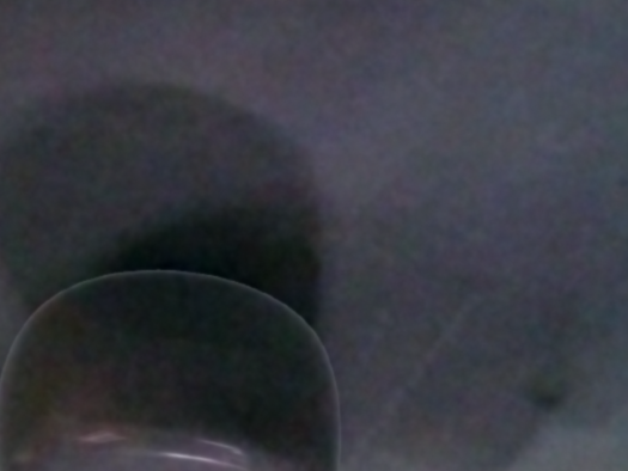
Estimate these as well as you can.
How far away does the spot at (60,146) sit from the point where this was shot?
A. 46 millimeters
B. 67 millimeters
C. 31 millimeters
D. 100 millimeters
B. 67 millimeters
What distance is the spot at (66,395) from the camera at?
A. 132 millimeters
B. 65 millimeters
B. 65 millimeters
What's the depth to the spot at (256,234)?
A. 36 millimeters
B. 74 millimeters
B. 74 millimeters
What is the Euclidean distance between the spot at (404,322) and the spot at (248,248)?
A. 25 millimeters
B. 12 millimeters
B. 12 millimeters
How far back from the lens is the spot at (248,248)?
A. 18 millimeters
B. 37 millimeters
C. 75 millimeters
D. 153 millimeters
C. 75 millimeters
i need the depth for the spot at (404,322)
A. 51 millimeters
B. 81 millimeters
B. 81 millimeters
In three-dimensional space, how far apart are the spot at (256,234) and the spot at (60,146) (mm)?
12 millimeters
